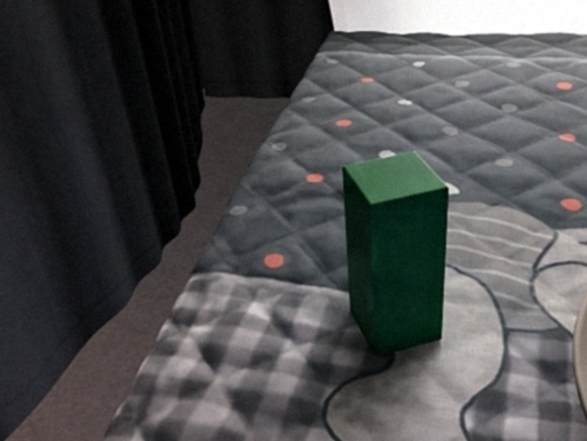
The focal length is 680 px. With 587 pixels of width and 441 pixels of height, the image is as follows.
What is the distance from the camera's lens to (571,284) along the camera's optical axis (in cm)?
27.8

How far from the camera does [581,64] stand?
0.459 m

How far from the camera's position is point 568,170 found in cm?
35.1

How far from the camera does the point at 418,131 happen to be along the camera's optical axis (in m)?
0.396

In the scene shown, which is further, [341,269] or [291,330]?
[341,269]

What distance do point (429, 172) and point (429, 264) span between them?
1.26 inches

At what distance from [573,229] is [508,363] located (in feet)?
0.309

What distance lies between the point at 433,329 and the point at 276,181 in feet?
0.441

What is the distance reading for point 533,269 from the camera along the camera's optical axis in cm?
28.7

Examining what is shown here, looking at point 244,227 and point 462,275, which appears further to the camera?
point 244,227

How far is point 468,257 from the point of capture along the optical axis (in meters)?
0.298

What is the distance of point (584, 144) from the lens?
37.2 centimetres

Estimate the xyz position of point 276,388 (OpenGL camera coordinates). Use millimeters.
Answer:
(-6, -60, -240)

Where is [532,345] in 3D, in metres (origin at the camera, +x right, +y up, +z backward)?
(0.089, -0.046, -0.250)

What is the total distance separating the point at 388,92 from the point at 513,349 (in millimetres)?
238

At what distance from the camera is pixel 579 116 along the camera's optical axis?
1.306 feet

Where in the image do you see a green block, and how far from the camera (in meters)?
(409, 316), 0.246 meters

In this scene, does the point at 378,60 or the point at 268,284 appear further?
the point at 378,60
